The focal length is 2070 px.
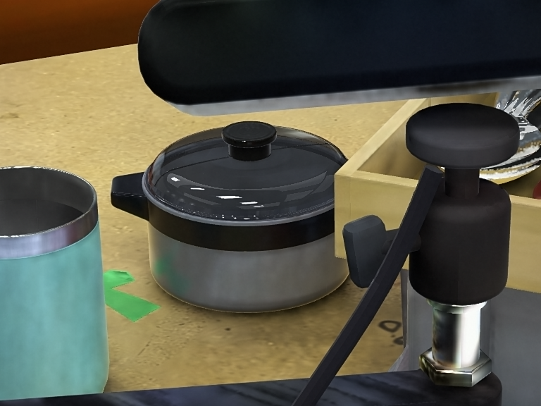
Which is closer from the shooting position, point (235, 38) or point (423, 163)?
point (235, 38)

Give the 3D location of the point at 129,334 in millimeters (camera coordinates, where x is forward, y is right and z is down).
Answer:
(1159, -79, 74)

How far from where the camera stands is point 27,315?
1.032m

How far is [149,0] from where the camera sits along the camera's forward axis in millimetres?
2797

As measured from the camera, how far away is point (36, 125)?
144.2 cm

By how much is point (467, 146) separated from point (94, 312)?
0.542 meters

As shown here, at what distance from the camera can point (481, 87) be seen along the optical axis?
55.7cm

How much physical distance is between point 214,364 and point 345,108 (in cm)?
37.8

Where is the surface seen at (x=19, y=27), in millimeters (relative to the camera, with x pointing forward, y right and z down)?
(2733, -332, -232)

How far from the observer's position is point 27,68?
1544mm

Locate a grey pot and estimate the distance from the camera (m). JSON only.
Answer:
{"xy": [246, 254], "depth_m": 1.158}

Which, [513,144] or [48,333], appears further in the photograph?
[48,333]

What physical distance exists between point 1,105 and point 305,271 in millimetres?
387

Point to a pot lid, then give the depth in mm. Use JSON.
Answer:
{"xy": [256, 172], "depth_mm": 1172}

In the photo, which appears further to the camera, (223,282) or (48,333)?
(223,282)

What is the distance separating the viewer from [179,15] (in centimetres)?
54.3

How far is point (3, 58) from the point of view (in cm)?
273.6

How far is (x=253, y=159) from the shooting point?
1.186m

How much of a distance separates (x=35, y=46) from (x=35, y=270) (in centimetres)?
175.2
